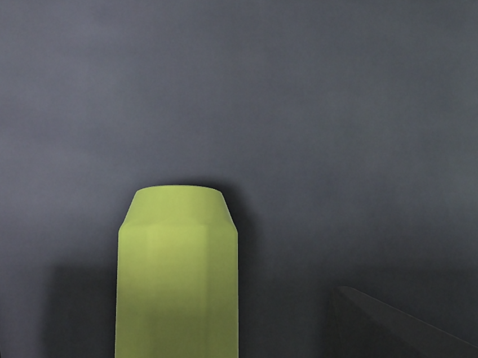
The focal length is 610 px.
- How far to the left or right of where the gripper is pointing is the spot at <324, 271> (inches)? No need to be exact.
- right by 1 inch
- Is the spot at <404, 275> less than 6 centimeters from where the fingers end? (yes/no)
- yes
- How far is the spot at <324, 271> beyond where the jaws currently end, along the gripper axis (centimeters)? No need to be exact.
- 2 centimeters
